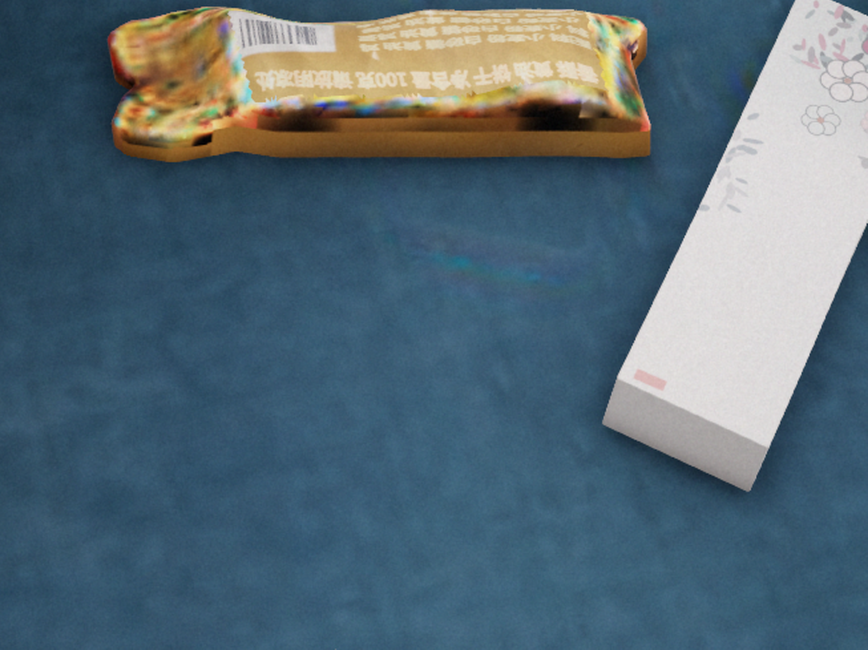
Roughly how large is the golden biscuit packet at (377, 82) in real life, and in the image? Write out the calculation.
Physical span ≈ 19.5 cm
Edges: (119, 85), (636, 80)
Span in the image = √((636 - 119)² + (85 - 80)²) = 517 px
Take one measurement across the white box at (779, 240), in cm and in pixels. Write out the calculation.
Physical span ≈ 5.8 cm
Edges: (699, 205), (845, 270)
Span in the image = √((845 - 699)² + (270 - 205)²) = 160 px
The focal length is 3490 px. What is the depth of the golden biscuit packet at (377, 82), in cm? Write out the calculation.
Distance = focal length · physical span / span in the image = 3490 · 19.5 / 517 = 131.6 cm
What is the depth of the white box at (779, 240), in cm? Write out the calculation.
Distance = focal length · physical span / span in the image = 3490 · 5.8 / 160 = 126.5 cm
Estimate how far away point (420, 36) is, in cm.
131.0
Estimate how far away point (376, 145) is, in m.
1.312
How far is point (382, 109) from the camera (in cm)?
129.6
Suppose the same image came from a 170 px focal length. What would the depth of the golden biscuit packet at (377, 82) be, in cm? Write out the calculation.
Distance = focal length · physical span / span in the image = 170 · 19.5 / 517 = 6.4 cm
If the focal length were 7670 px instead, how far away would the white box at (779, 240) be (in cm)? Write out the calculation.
Distance = focal length · physical span / span in the image = 7670 · 5.8 / 160 = 278.0 cm
